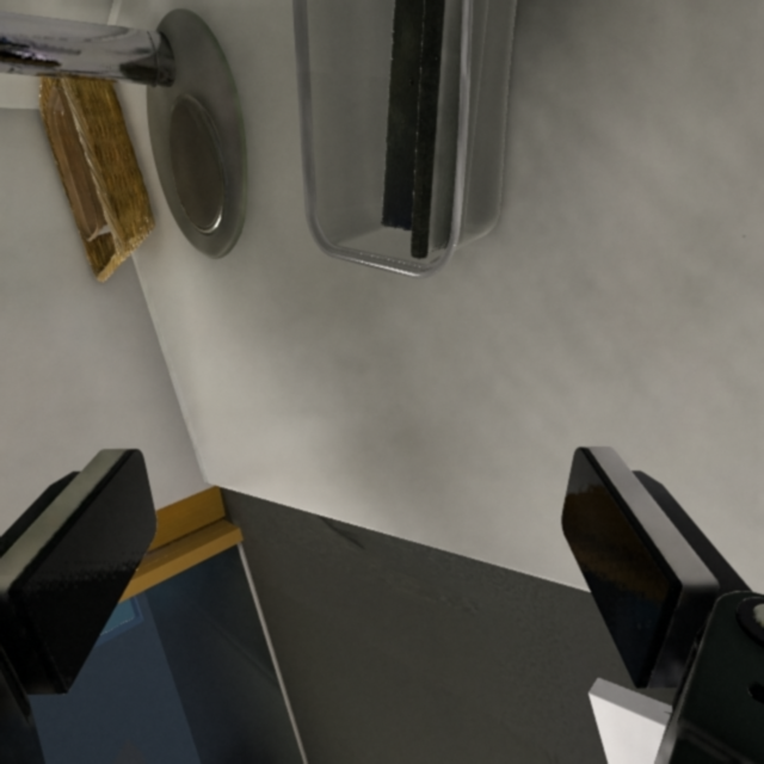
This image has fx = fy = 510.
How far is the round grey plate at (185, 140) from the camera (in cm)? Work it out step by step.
Actual size: about 11.7 cm
Opposite edges: (174, 110), (212, 224)
Size in the image = sqrt((212 - 174)^2 + (224 - 110)^2) = 120 px
Distance = focal length * actual size / size in the image = 510 * 11.7 / 120 = 49.7 cm
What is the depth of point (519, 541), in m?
0.314
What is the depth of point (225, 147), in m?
0.451
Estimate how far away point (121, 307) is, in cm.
73.7
